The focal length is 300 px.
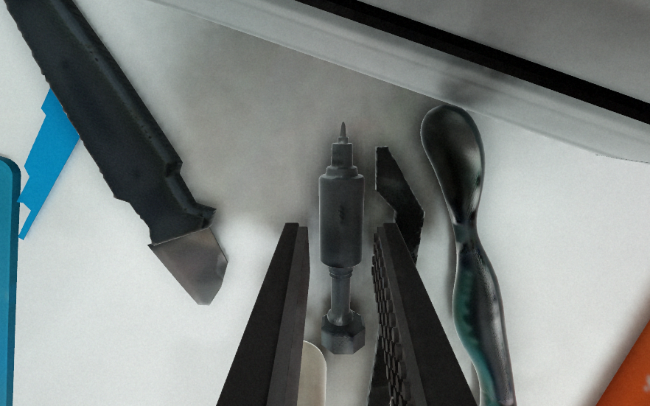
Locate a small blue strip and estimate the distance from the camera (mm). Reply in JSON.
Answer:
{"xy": [54, 143], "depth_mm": 111}

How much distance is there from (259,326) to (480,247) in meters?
0.079

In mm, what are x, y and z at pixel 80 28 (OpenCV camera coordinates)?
(-74, -53, 97)

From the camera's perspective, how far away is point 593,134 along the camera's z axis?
0.075 m

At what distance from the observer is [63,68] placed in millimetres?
100

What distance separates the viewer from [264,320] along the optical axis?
0.067m

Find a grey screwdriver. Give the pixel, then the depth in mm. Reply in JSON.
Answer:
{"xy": [346, 205], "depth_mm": 98}

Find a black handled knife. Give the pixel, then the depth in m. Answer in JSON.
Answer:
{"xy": [116, 147], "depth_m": 0.106}

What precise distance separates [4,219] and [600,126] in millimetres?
189

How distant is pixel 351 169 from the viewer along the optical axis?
0.099 meters

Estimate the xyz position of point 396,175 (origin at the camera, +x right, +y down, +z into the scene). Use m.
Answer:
(0.025, -0.009, 0.105)

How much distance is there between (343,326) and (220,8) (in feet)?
0.348

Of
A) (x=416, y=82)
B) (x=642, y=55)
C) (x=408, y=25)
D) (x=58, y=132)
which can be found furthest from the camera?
(x=58, y=132)

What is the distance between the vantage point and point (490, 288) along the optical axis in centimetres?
10.4

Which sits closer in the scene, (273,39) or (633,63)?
(633,63)

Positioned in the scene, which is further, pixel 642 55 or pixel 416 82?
pixel 416 82

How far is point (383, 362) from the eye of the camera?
127 mm

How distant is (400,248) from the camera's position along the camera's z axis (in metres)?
0.088

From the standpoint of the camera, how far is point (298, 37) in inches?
3.11

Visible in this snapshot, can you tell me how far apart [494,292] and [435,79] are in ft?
0.250
